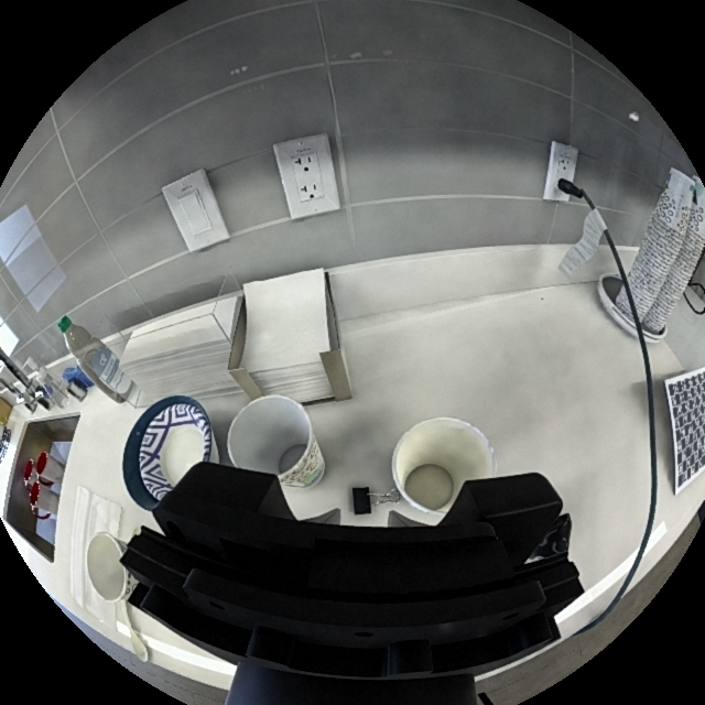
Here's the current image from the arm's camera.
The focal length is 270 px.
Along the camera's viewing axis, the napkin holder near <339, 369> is 32 cm out.
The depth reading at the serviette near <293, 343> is 34 cm.
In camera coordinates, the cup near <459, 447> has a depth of 24 cm.
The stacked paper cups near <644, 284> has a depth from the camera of 30 cm.
